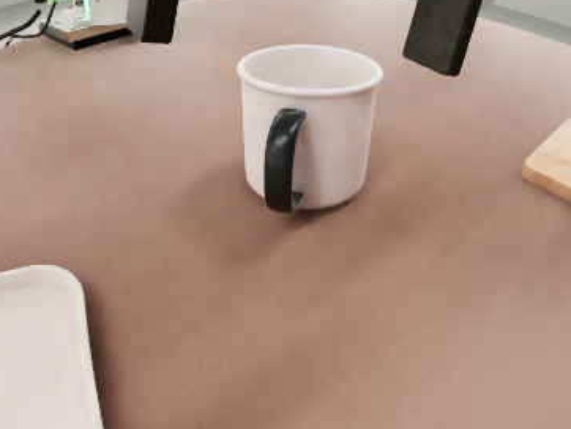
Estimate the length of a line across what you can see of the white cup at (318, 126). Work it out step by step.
Actual size: about 8.3 cm
Opposite edges: (244, 133), (372, 122)
Size in the image = sqrt((372 - 244)^2 + (133 - 122)^2) = 128 px
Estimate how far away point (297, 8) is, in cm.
85.1
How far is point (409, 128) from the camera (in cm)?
42.6
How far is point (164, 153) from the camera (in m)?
0.365
